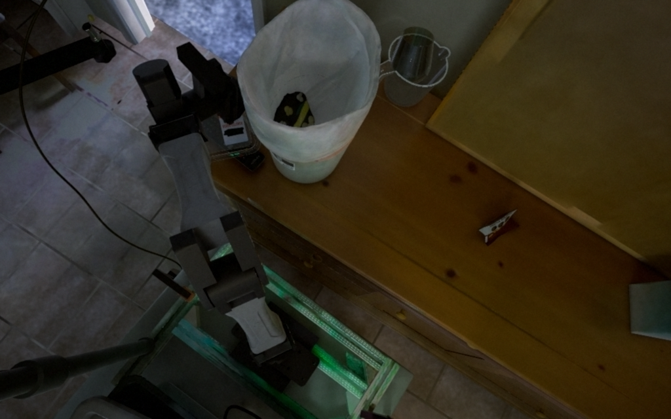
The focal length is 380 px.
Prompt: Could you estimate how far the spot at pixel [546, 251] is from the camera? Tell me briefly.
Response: The spot at pixel [546, 251] sits about 34.8 in away.

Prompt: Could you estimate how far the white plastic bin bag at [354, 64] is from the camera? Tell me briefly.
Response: The white plastic bin bag at [354, 64] sits about 26.1 in away.

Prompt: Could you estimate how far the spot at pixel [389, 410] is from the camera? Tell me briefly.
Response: The spot at pixel [389, 410] sits about 34.7 in away.

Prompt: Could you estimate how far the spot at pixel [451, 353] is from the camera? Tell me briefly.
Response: The spot at pixel [451, 353] sits about 58.8 in away.

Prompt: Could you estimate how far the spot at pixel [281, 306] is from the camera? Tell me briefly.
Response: The spot at pixel [281, 306] sits about 35.9 in away.

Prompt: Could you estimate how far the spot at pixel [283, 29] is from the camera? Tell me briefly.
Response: The spot at pixel [283, 29] sits about 24.3 in away.

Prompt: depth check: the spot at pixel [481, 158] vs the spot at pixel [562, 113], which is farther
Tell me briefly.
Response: That's the spot at pixel [481, 158].

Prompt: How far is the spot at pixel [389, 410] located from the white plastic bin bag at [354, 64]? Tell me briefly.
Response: About 29.7 in, straight-line.

